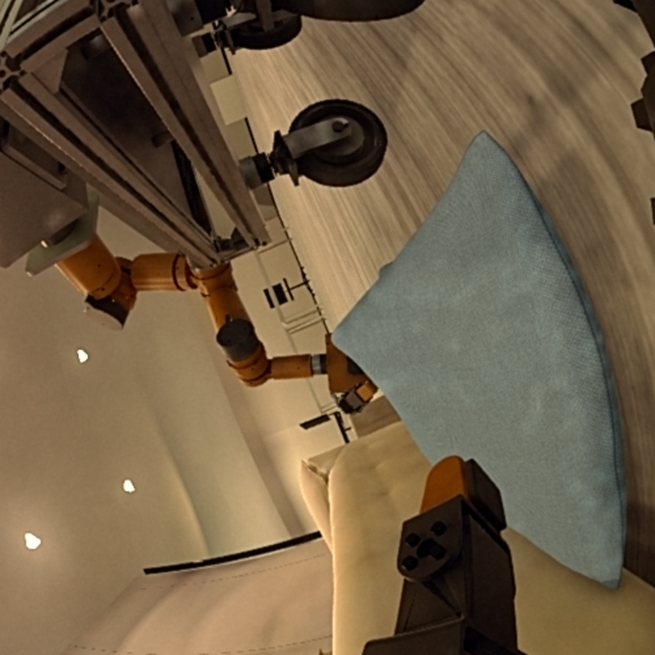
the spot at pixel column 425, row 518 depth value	3.4 inches
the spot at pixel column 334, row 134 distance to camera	19.5 inches
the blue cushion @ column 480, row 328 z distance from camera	10.8 inches
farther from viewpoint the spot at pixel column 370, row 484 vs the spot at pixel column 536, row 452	the spot at pixel column 370, row 484
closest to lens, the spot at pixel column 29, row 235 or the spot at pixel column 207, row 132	the spot at pixel column 207, row 132
